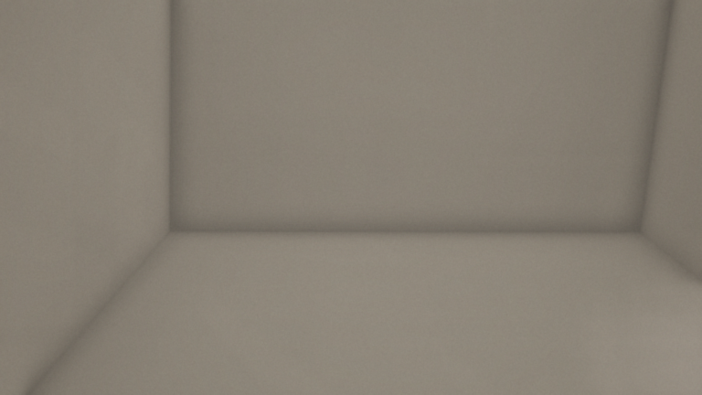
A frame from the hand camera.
Is the surface at column 198, row 381 at a shallower depth than the surface at column 433, row 174?
Answer:
yes
Of the surface at column 455, row 66 and the surface at column 401, row 325, is the latter farther from the camera?
Answer:
no
In this image, which is closer: the surface at column 311, row 158 or the surface at column 5, row 394? Reply in plain English.
Answer:
Closer: the surface at column 5, row 394
What distance is the surface at column 340, row 152 from the camera at? Reply in plain English.
Answer:
The surface at column 340, row 152 sits about 15.8 cm away.
If you measured straight from the surface at column 311, row 158 to the surface at column 401, row 325 with a ruler, what would you get? Reply in plain English.
Answer:
Just about 5.4 cm.
Can you estimate how far the surface at column 340, row 152 is from the surface at column 433, row 174? Reply in plain English.
Answer:
2.0 cm
